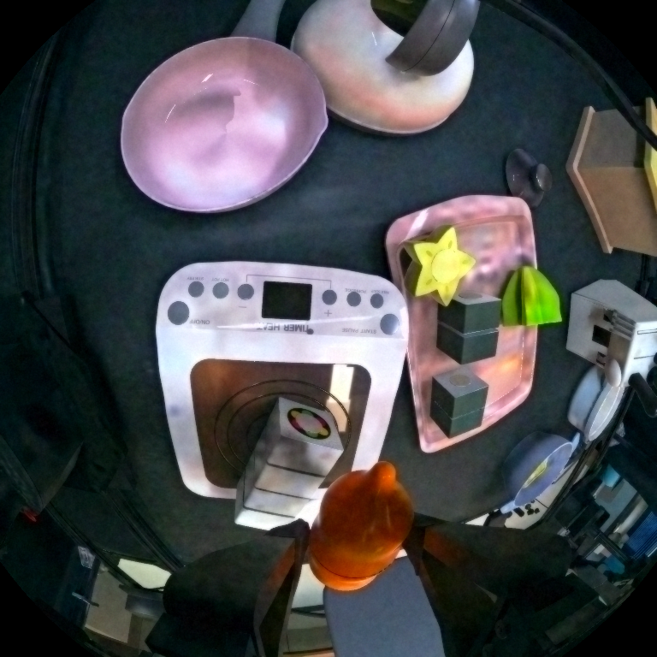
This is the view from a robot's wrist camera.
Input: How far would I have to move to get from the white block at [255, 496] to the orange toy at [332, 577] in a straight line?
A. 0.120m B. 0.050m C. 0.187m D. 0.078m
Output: D. 0.078m
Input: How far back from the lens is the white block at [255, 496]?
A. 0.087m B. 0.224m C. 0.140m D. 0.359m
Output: C. 0.140m
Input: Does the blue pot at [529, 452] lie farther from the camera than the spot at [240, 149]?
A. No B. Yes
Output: B. Yes
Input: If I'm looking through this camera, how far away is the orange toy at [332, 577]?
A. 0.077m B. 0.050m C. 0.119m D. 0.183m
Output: A. 0.077m
